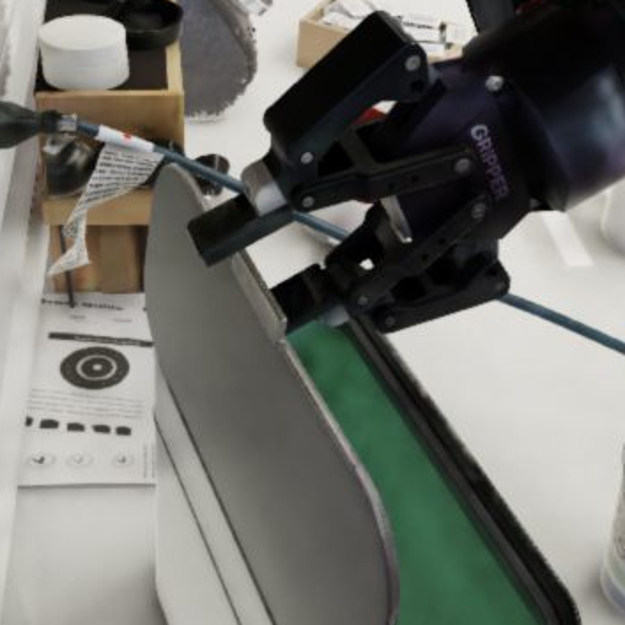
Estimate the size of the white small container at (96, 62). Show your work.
Physical size ~ 6.2 cm
Edges: (42, 57), (125, 49)
Size in pixels = sqrt((125 - 42)**2 + (57 - 49)**2) = 83 px
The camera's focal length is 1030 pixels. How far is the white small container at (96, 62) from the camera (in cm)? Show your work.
Distance = focal length * physical size / size in pixels = 1030 * 6.2 / 83 = 76.9 cm
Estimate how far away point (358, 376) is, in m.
0.570
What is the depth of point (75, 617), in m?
0.649
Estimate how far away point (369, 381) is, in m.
0.557
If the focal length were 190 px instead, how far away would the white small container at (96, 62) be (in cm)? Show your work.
Distance = focal length * physical size / size in pixels = 190 * 6.2 / 83 = 14.2 cm
